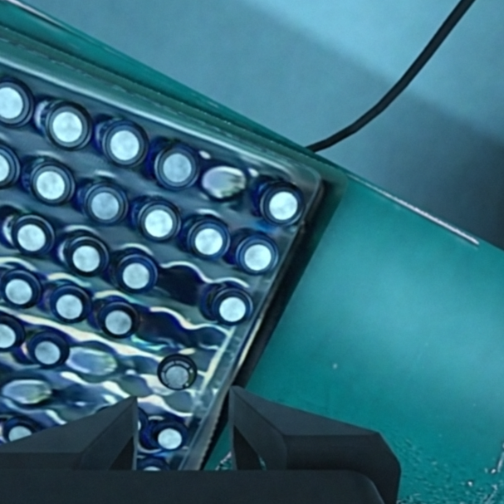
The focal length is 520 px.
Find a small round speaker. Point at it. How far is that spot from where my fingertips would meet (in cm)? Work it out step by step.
Where the fingertips would meet: at (183, 409), depth: about 16.8 cm
Small round speaker: at (180, 376), depth: about 20.1 cm
Forward = object depth - fingertip depth = 20.1 - 16.8 = 3.3 cm
Right of the fingertips: about -0.1 cm
Down from the fingertips: about -0.5 cm
Straight-line distance = sqrt(forward^2 + right^2 + down^2) = sqrt(3.3^2 + (-0.1)^2 + (-0.5)^2) = 3.3 cm
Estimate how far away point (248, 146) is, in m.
0.17
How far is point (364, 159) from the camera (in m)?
0.91
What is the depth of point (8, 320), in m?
0.20
